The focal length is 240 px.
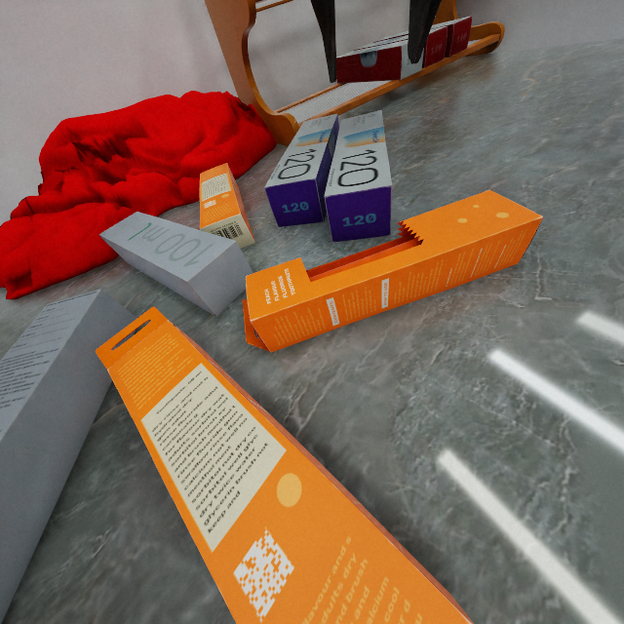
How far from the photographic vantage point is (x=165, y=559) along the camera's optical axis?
3.73 inches

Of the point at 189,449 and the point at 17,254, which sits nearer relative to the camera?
the point at 189,449

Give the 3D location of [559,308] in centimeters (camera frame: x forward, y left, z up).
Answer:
(12.2, -12.5, 0.2)

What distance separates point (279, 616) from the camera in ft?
0.19

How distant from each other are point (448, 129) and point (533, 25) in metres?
0.43

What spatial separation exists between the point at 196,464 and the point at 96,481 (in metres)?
0.08

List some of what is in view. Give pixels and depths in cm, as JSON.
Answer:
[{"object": "orange box", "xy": [224, 190], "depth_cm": 24.6}, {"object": "gray box", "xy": [214, 285], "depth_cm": 16.5}]

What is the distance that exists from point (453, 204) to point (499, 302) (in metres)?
0.06

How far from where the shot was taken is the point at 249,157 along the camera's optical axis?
14.40 inches

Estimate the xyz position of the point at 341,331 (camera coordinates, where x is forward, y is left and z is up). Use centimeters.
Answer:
(14.4, -1.8, -1.1)

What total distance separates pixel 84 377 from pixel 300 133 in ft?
1.04

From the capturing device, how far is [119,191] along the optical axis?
0.997 feet

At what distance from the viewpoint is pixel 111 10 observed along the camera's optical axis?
1.196 feet

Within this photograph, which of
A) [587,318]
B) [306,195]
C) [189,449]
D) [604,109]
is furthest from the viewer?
[604,109]

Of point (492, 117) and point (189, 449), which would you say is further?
point (492, 117)

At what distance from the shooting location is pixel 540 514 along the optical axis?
80mm

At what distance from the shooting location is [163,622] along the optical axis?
0.08 metres

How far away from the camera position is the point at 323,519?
0.07m
